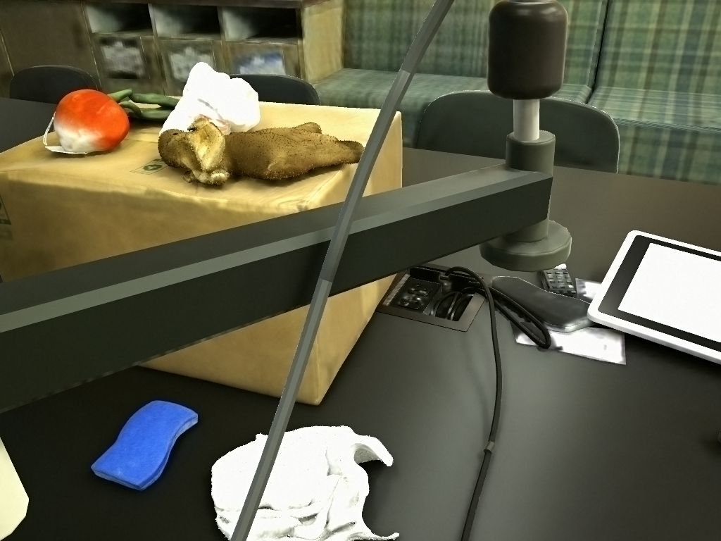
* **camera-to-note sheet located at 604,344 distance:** 33.7 in
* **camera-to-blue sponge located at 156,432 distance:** 28.0 in
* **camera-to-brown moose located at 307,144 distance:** 27.4 in
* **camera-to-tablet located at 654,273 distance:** 35.4 in
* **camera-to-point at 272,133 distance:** 28.4 in
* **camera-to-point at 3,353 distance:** 4.8 in
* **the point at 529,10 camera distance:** 7.9 in
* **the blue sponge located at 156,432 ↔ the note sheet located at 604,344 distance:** 23.0 in
